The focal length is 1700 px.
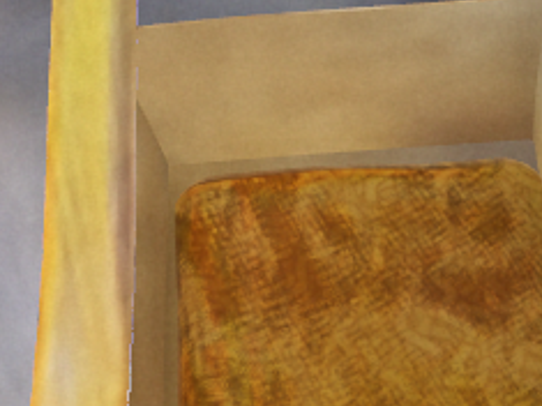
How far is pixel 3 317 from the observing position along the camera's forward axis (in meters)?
0.458

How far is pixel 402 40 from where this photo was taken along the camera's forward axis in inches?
16.46

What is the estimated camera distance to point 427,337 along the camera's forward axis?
1.331 ft

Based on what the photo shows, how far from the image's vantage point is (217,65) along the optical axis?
43.0 cm

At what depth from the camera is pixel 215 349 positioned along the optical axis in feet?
1.344

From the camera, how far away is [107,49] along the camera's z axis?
0.946 feet

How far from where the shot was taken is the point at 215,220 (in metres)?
0.438

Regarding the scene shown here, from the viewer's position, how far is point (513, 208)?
43.1 cm

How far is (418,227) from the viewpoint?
42.8cm
